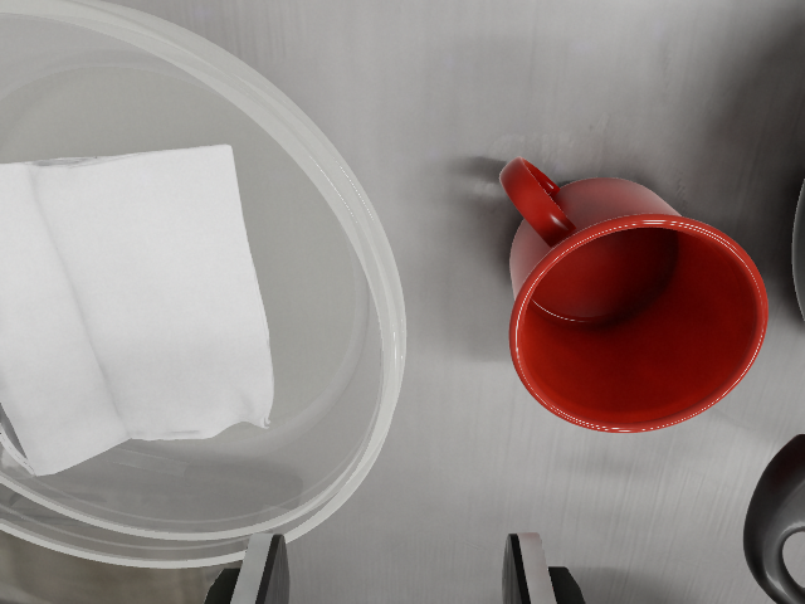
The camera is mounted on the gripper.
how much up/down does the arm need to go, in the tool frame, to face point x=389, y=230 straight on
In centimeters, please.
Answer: Up by 1.8 cm.
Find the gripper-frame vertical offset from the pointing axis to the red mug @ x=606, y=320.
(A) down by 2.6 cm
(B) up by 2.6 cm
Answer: (A)
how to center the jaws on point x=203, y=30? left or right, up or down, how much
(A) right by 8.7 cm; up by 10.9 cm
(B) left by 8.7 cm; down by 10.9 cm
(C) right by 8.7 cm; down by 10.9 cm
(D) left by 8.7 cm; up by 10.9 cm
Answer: (D)
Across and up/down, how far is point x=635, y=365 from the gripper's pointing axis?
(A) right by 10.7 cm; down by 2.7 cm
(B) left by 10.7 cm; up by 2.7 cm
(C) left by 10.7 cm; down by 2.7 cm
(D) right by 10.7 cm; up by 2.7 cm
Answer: (A)
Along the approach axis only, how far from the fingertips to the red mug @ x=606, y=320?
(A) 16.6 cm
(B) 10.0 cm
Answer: (A)
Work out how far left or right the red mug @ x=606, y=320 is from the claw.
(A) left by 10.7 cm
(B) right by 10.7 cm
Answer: (B)
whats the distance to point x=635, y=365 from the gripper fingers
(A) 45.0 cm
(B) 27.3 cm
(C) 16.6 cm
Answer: (C)
